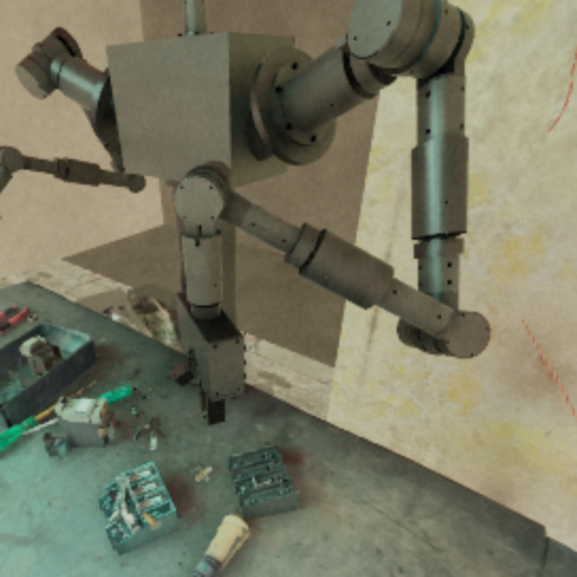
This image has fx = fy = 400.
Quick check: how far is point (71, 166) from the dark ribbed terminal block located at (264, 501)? Roughly 98.6 cm.
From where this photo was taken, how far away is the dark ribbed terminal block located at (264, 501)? Roughly 45.6 cm.
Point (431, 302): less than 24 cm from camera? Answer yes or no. No.
